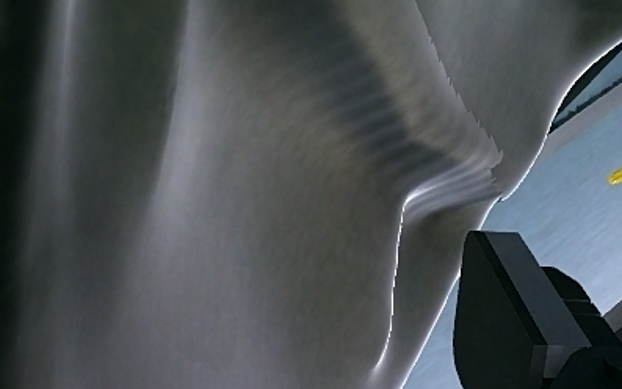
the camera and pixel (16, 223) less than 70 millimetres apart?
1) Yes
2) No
2)
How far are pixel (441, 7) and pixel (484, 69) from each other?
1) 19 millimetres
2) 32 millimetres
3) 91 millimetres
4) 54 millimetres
4)
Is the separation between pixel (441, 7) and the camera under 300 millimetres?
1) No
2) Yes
2)
